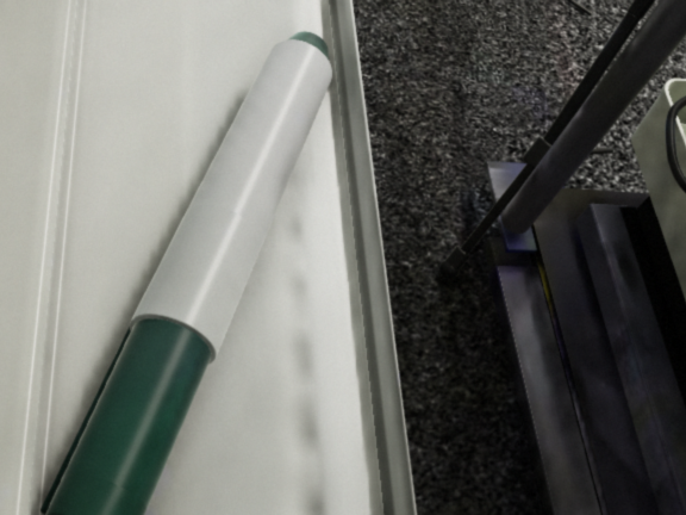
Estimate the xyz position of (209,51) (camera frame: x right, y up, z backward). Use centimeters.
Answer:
(-3.7, 5.6, -24.7)

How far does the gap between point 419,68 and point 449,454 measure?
0.551 meters

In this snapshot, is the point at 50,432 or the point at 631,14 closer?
the point at 50,432

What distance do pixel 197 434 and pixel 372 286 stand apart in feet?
0.176

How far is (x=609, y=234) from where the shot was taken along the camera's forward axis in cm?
103.1

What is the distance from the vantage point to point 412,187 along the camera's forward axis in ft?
3.684

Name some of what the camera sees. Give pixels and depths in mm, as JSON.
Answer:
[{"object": "green capped white marker", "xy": [206, 243], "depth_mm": 192}]

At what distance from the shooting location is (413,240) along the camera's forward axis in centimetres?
108.0

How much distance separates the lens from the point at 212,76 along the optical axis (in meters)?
0.243

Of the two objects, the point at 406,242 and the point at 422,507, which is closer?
the point at 422,507

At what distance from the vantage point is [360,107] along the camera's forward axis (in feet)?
0.780

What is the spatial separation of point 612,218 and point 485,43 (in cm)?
38.5

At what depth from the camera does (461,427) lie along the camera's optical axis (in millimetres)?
964

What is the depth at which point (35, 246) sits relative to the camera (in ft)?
0.563

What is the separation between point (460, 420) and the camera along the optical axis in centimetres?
96.8

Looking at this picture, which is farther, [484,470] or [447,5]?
[447,5]

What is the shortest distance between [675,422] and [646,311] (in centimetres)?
12.7

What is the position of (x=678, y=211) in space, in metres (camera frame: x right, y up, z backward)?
(0.355, 0.049, -0.959)
